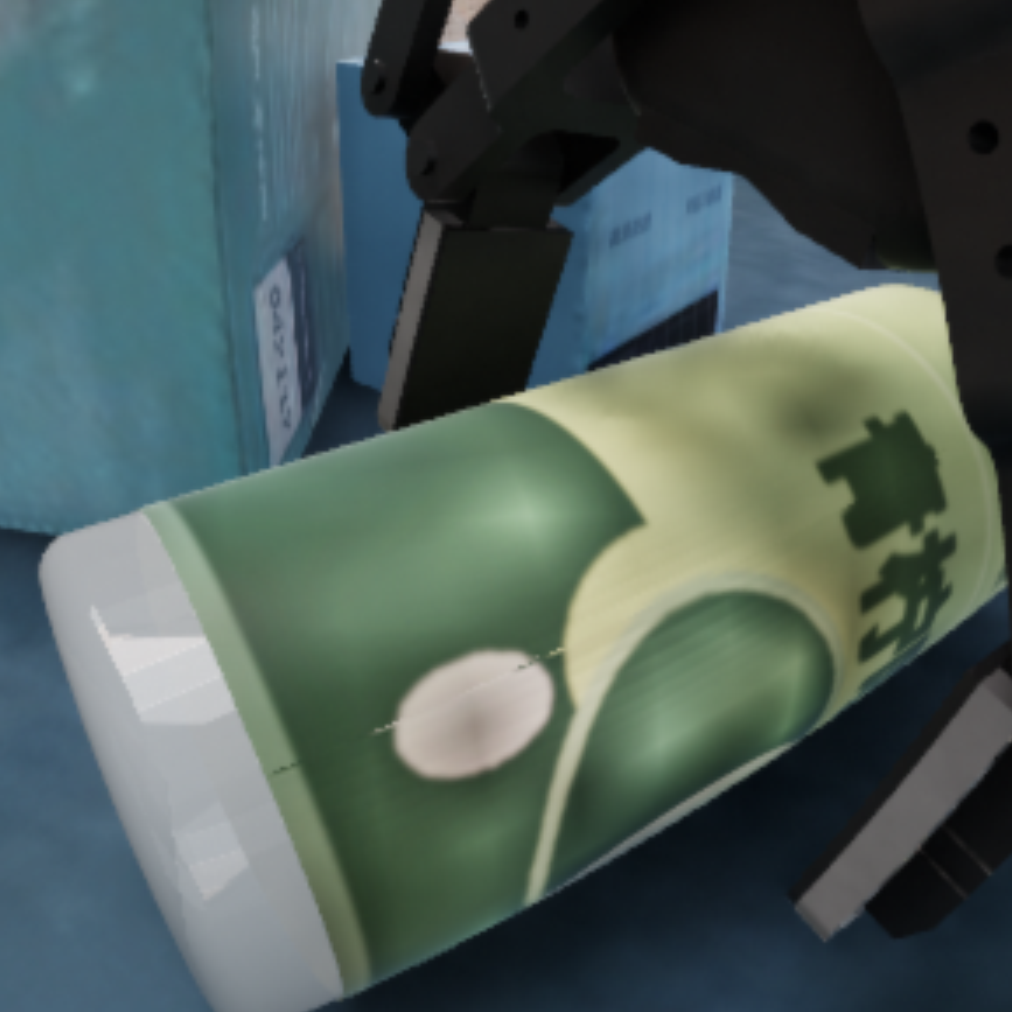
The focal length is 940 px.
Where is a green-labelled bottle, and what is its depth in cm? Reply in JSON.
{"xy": [667, 621], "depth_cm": 9.3}
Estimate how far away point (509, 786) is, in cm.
8.3
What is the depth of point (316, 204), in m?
0.213
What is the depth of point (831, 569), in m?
0.105
